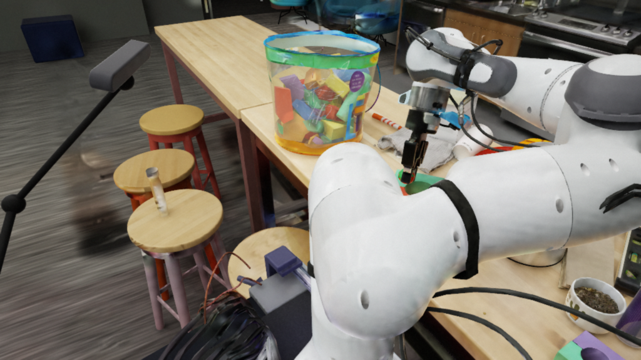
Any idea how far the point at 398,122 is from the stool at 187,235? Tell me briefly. Estimated: 0.82 metres.
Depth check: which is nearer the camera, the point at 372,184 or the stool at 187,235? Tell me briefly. The point at 372,184 is nearer.
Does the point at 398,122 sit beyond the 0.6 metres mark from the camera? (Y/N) Y
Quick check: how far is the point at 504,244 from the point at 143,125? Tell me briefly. My estimate is 2.03 metres.
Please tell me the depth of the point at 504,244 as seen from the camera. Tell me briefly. About 0.38 metres from the camera.
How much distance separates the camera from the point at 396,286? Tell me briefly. Maybe 0.31 metres.
